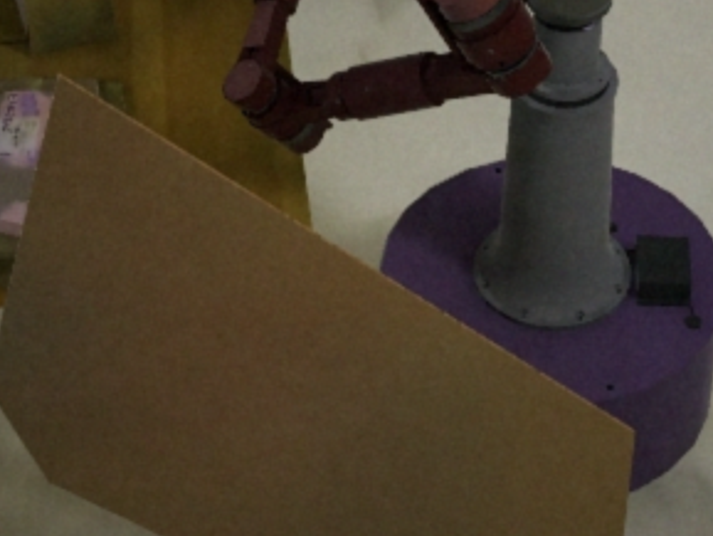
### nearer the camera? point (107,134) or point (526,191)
point (107,134)

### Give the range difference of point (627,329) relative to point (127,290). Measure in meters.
by 0.64 m

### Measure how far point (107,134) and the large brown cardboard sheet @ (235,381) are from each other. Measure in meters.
I get 0.41 m.

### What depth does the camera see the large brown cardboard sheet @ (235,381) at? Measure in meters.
Around 2.96 m.

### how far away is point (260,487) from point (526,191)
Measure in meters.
About 0.66 m, straight-line.

